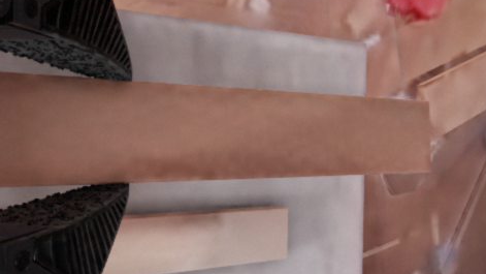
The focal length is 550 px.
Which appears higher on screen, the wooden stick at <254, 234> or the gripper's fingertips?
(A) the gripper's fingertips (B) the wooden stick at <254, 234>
A
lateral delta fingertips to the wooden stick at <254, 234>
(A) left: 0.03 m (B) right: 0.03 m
B
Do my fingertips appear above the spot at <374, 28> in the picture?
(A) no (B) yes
A
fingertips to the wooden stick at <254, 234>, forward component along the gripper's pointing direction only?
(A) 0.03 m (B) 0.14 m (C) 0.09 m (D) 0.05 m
C
